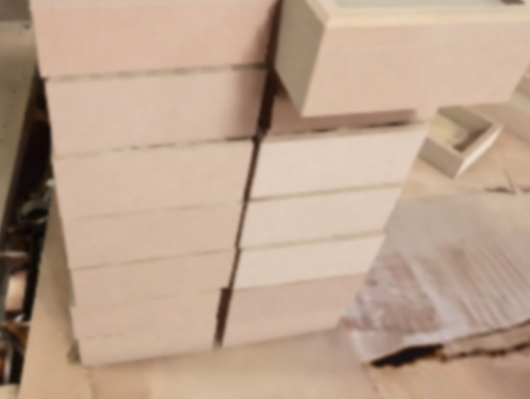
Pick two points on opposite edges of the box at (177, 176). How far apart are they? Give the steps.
Real span ≈ 13.0 cm
Opposite edges: (54, 175), (247, 177)
Span in the image = √((247 − 54)² + (177 − 175)²) = 193 px
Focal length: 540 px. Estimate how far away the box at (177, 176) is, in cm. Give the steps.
Distance = focal length × real span / span in the image = 540 × 13.0 / 193 = 36.4 cm
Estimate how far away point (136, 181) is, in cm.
35.8
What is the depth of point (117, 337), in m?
0.50
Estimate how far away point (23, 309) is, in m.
0.64
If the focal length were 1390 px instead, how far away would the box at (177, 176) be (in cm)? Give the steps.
Distance = focal length × real span / span in the image = 1390 × 13.0 / 193 = 93.6 cm
